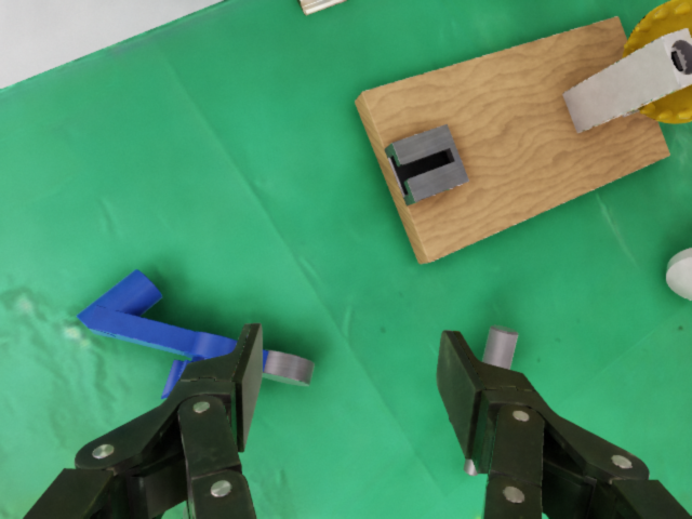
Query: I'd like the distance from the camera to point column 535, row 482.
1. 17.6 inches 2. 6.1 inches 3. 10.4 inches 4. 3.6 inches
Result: 4
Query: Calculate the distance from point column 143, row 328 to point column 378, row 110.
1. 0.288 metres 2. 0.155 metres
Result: 2
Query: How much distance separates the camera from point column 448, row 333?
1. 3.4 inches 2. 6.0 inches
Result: 2
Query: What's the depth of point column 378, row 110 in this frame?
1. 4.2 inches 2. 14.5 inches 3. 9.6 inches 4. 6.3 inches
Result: 3
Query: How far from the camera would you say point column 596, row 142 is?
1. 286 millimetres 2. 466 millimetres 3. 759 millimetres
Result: 1
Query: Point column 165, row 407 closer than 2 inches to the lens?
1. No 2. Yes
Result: 1
